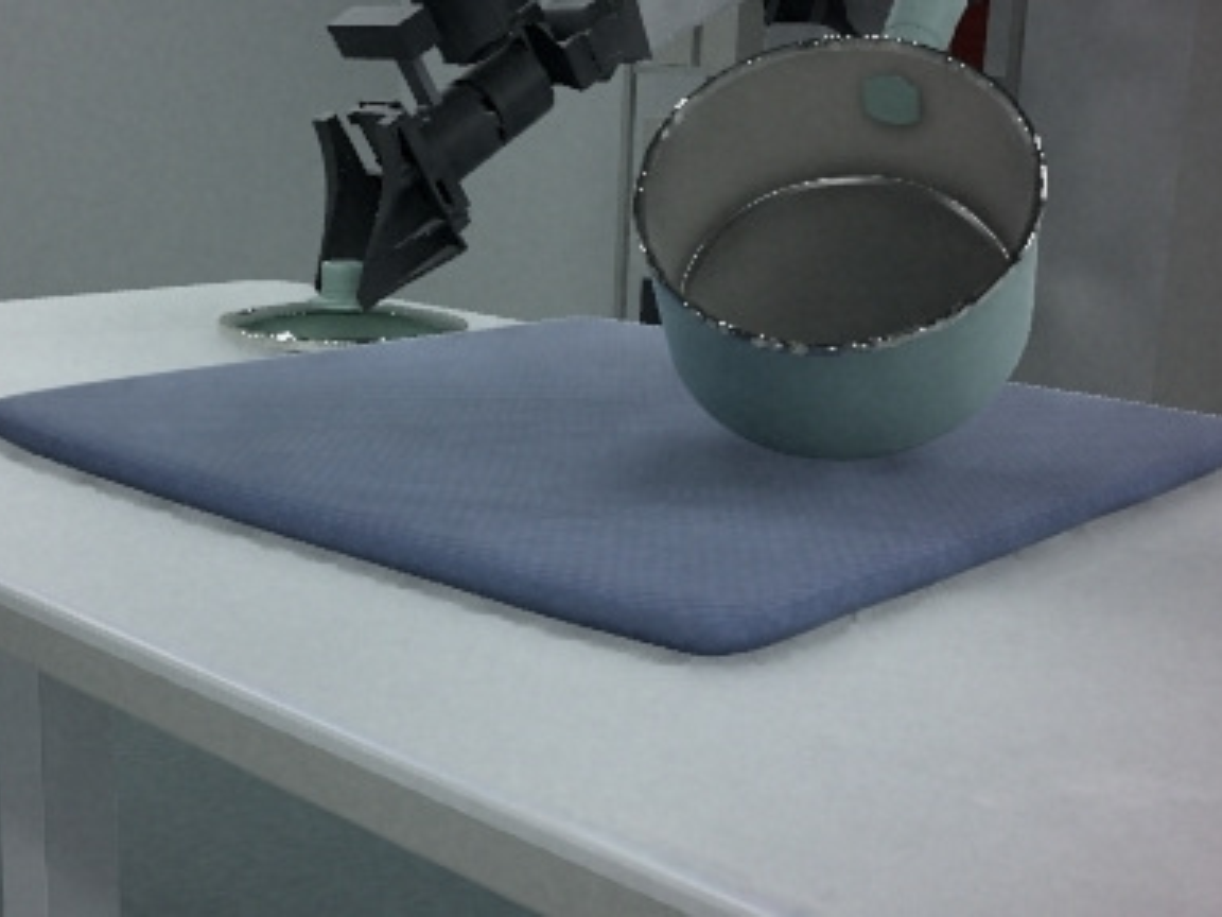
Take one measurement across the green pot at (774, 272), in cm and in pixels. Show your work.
Real span ≈ 18.8 cm
Edges: (778, 47), (928, 442)
Span in pixels = √((928 - 778)² + (442 - 47)²) = 423 px
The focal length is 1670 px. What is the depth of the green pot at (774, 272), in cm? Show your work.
Distance from the camera = focal length × real span / span in pixels = 1670 × 18.8 / 423 = 74.2 cm
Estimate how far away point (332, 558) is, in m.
0.612
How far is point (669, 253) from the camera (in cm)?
77.4
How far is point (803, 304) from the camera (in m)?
0.775
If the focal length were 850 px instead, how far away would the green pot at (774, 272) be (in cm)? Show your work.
Distance from the camera = focal length × real span / span in pixels = 850 × 18.8 / 423 = 37.8 cm
